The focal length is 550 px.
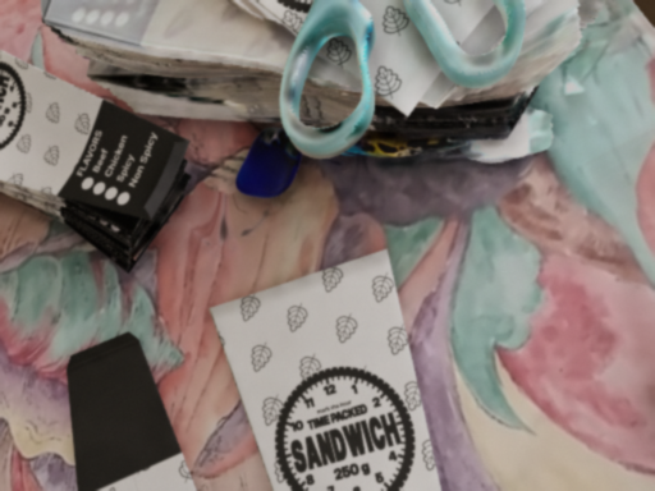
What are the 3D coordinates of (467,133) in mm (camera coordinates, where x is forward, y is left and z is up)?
(327, -84, 67)

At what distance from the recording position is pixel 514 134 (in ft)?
1.084

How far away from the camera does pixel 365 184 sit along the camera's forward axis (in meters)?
0.357

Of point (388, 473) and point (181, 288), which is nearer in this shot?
point (388, 473)

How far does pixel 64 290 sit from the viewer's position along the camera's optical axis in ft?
1.259

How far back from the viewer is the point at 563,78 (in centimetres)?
34.8

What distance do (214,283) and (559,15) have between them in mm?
249

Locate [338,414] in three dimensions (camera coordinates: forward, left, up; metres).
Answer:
(0.316, -0.006, -0.098)

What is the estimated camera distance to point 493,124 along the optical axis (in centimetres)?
31.3

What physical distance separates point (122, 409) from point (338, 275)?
16.1 centimetres

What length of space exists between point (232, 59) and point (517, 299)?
0.208m

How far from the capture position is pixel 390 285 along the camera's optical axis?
0.328m

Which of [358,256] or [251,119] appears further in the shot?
[251,119]

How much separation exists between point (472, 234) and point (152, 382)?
0.220 metres

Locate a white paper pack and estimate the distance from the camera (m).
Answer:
(302, 400), 0.323 m

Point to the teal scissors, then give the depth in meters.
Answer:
[323, 30], 0.261 meters

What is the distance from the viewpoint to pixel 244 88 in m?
0.349

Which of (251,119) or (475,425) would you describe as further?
(251,119)

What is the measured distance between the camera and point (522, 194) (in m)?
0.331
